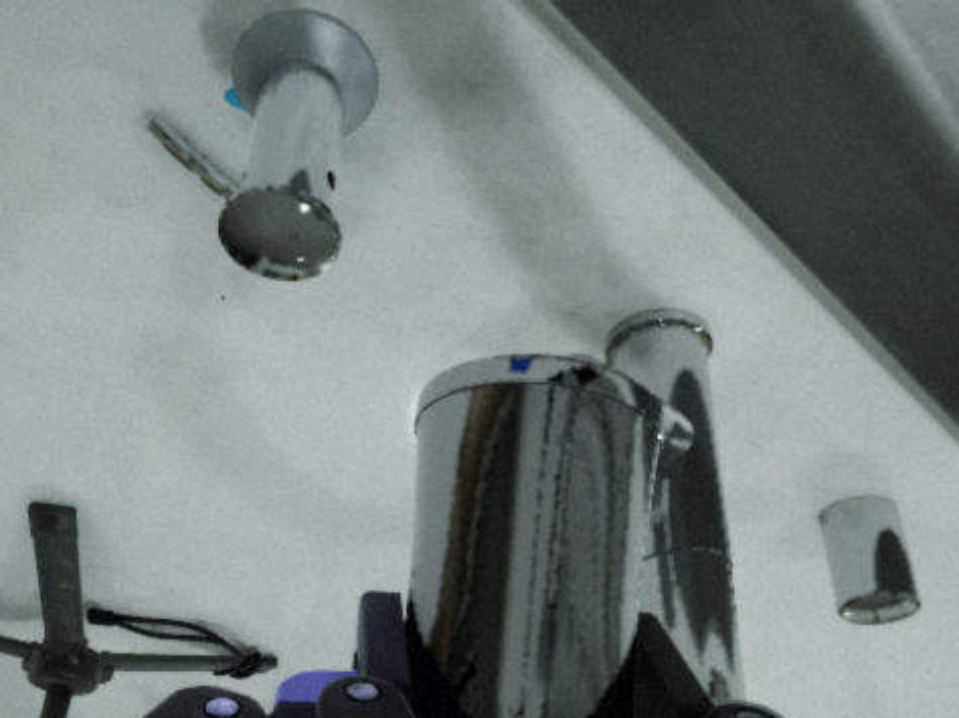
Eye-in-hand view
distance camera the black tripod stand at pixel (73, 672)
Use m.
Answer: About 0.682 meters.
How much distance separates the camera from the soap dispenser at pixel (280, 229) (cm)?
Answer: About 27.2 centimeters.
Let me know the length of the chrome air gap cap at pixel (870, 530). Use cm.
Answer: About 7.4 centimeters.
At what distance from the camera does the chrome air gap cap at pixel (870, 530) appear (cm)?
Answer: About 51.6 centimeters.
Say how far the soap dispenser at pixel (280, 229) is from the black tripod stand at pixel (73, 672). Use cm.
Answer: About 50.5 centimeters.
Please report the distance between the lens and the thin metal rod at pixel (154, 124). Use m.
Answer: About 0.333 meters.
